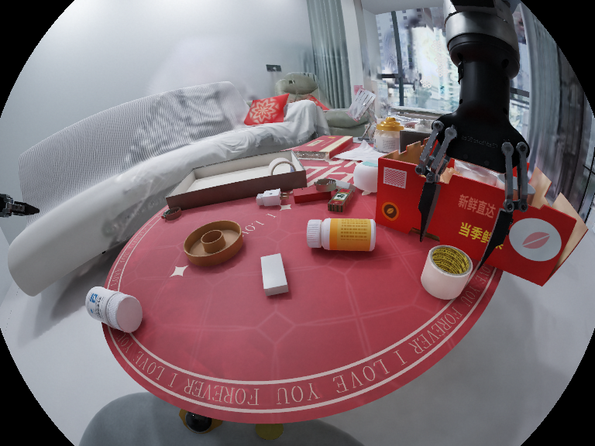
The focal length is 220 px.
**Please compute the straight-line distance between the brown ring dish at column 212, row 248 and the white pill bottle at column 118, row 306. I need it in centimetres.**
14.1 centimeters

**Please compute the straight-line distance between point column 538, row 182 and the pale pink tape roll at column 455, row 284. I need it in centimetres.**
35.7 centimeters

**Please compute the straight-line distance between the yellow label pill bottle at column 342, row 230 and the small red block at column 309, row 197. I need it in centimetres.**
14.7 centimeters

